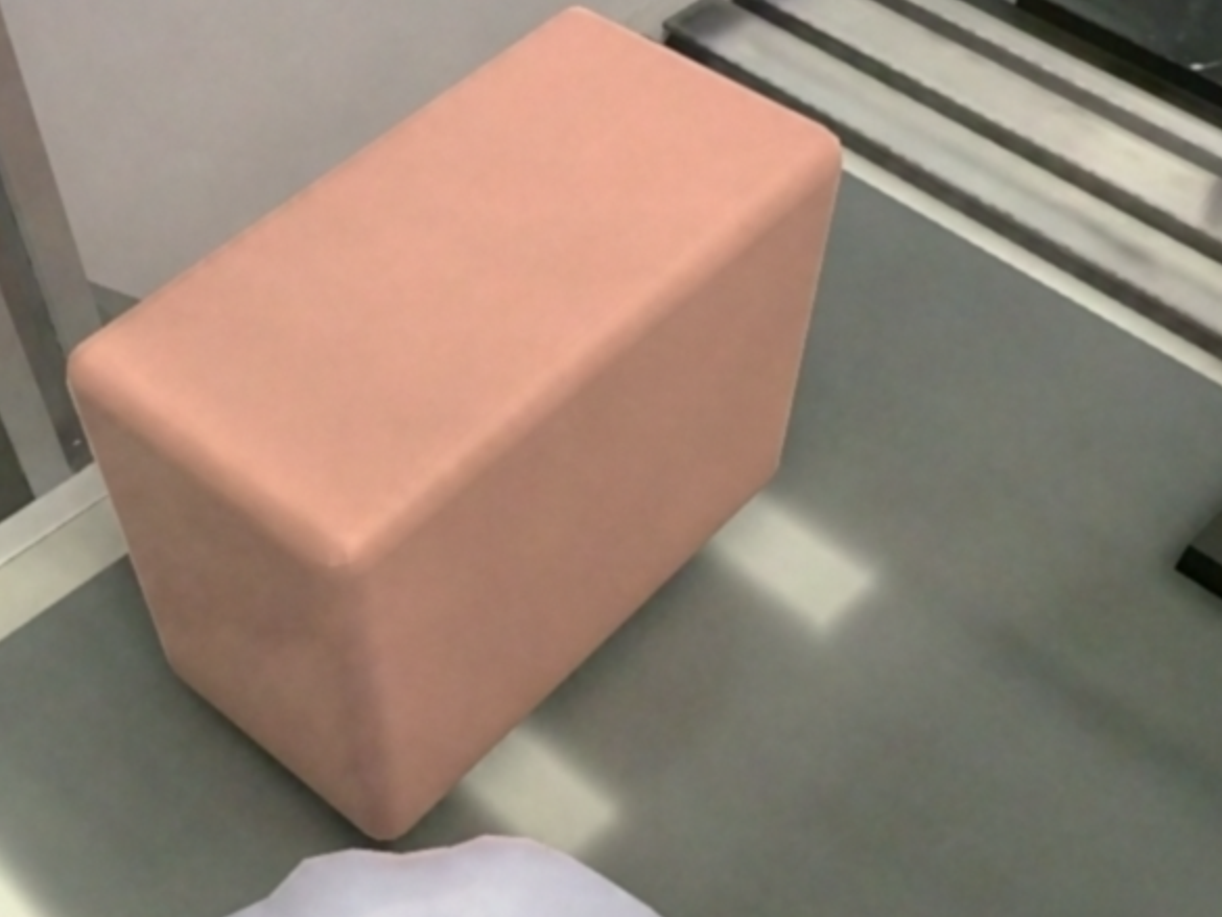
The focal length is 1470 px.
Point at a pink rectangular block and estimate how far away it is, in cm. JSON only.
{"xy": [617, 391], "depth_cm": 24.3}
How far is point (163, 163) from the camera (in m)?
0.34
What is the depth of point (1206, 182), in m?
0.39
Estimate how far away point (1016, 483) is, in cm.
33.4
